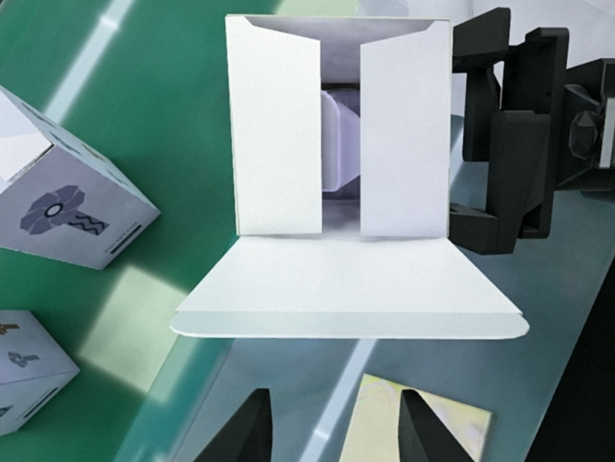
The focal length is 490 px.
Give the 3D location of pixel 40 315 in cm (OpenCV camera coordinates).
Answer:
(-22.7, 7.2, 42.4)

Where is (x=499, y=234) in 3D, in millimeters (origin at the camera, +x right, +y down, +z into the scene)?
(96, 2, 242)

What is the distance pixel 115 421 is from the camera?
0.404 m

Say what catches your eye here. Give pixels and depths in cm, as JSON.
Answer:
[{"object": "white carton", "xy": [346, 279], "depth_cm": 11.9}]

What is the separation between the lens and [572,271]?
396 millimetres

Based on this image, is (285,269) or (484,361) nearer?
(285,269)

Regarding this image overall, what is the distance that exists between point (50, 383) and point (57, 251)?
4.32 inches

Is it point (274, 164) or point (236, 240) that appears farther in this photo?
point (236, 240)

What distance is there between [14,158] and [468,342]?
339mm

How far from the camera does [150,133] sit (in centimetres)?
44.8

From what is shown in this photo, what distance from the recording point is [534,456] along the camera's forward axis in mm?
828

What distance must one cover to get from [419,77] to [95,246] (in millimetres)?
315

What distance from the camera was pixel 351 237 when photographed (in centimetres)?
16.6

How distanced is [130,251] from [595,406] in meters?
0.834

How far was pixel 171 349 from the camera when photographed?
0.407 metres

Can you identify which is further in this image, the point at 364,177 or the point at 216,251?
the point at 216,251

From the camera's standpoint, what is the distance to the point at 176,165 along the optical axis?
1.448ft

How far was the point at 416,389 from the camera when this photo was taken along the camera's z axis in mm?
385
